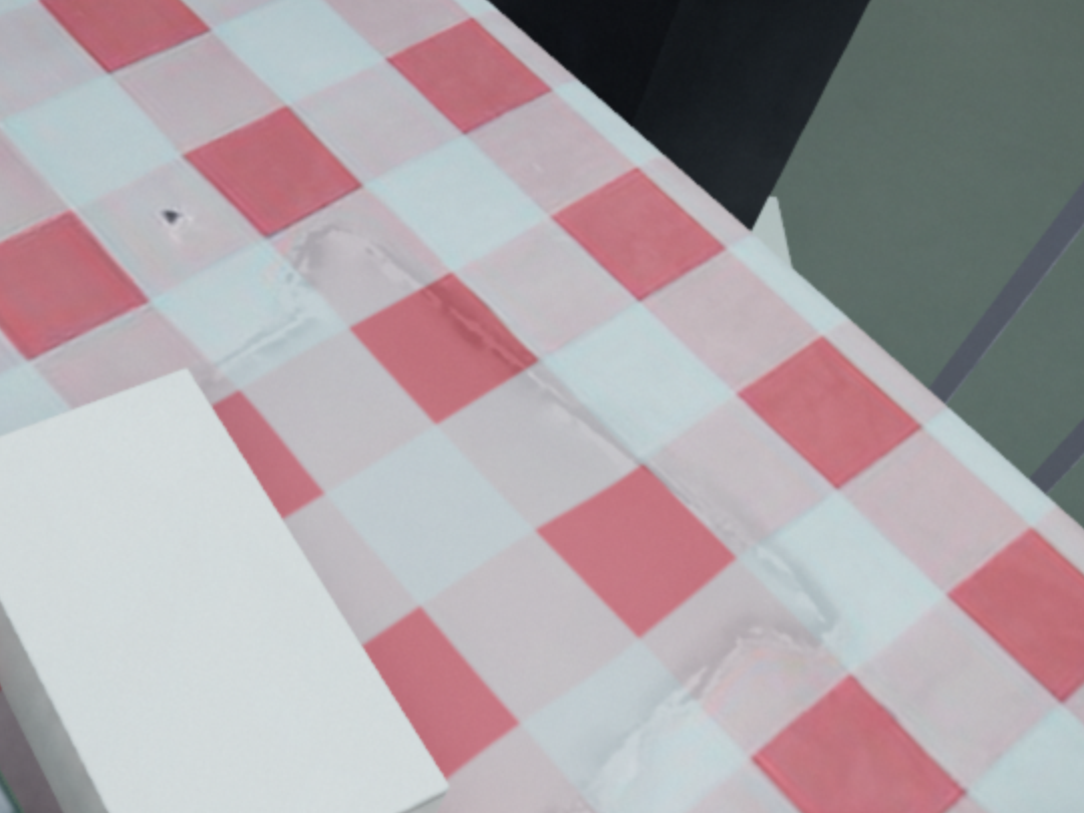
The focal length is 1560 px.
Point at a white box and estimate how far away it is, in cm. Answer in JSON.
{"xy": [227, 785], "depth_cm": 30.9}
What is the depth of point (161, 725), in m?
0.31
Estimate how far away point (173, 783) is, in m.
0.31
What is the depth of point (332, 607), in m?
0.33
